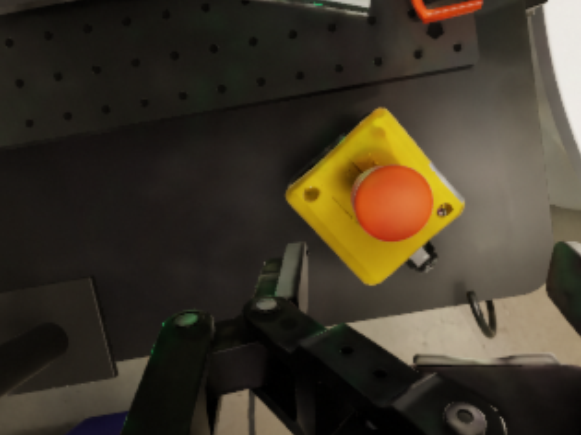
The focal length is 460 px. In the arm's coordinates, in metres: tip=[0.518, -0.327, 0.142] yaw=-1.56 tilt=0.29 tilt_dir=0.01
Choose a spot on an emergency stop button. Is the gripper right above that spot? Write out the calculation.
Emergency stop button: pixel (367, 214)
Where the gripper would land: (403, 236)
Gap right in the picture: about -0.017 m
Gap up in the picture: about 0.010 m
Picture right, in the arm's axes = (cos(yaw), sin(yaw)) = (cos(-1.56), sin(-1.56)) = (0.011, -1.000)
Picture up, in the arm's axes = (-sin(yaw), cos(yaw)) = (1.000, 0.011)
Move = gap right * picture right + gap up * picture up = -0.017 * (0.011, -1.000) + 0.010 * (1.000, 0.011) = (0.010, 0.017) m
Goal = tip + move = (0.518, -0.327) + (0.010, 0.017) = (0.528, -0.310) m
Distance to move = sqrt(0.010^2 + 0.017^2) = 0.01972 m
Lined up (within 0.02 m)? 0.01972 < 0.02, so yes
